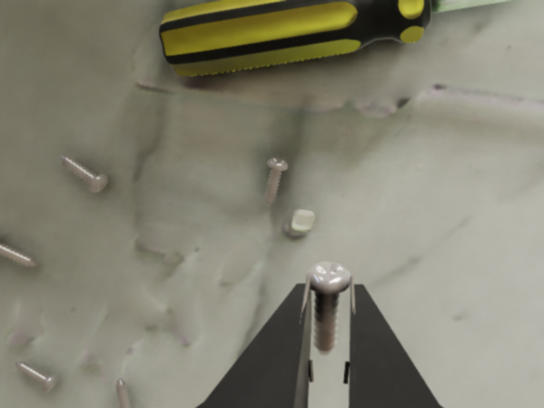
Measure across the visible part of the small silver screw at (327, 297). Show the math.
Physical span ≈ 1.4 cm
Edge pixels: (327, 261), (327, 354)
Span in the image = 354 - 261 = 93 px
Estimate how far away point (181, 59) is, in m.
0.13
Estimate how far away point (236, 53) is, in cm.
12.9
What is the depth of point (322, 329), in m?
0.07
